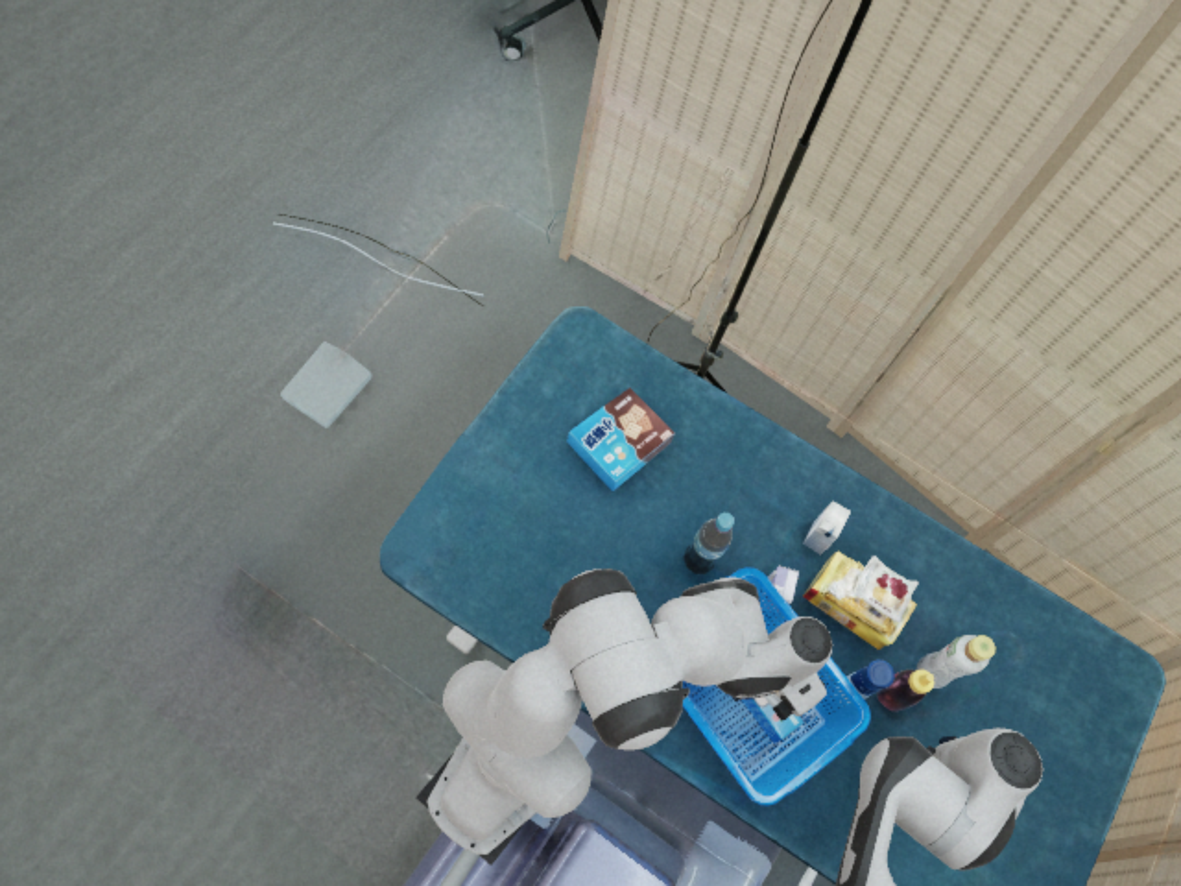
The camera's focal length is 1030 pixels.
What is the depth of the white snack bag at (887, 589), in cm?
182.1
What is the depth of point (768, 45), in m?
2.07
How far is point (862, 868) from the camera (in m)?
1.17
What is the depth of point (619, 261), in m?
2.96
